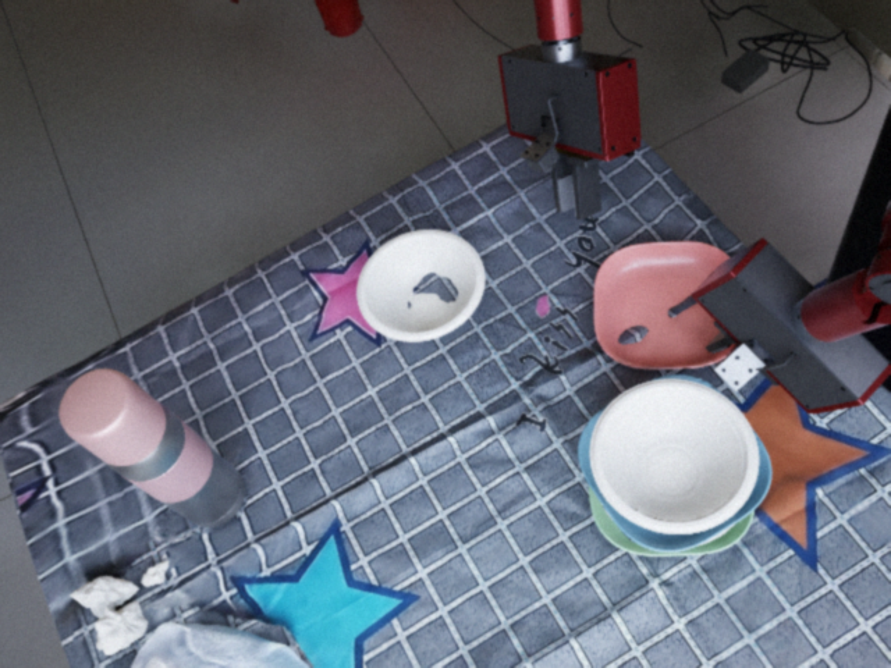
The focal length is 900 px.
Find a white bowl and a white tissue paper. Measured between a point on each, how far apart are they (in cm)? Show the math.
White bowl: pixel (678, 437), depth ~ 80.7 cm
White tissue paper: pixel (130, 624), depth ~ 85.3 cm
Gap in the image plane ~ 54.1 cm
Depth gap = 85.3 - 80.7 = 4.6 cm
Straight-line distance = sqrt(gap in the image plane**2 + depth gap**2) = sqrt(54.1**2 + 4.6**2) = 54.3 cm
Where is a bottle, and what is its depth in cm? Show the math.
Position in the image: (213, 498)
Edge pixels: (159, 500), (208, 444)
Apparent size = sqrt((208 - 159)**2 + (500 - 444)**2) = 74 px
Actual size ~ 6.7 cm
Distance from the camera = focal length * actual size / apparent size = 900 * 6.7 / 74 = 81.5 cm
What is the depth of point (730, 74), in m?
1.74
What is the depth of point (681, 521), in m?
0.74
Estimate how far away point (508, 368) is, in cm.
93.3
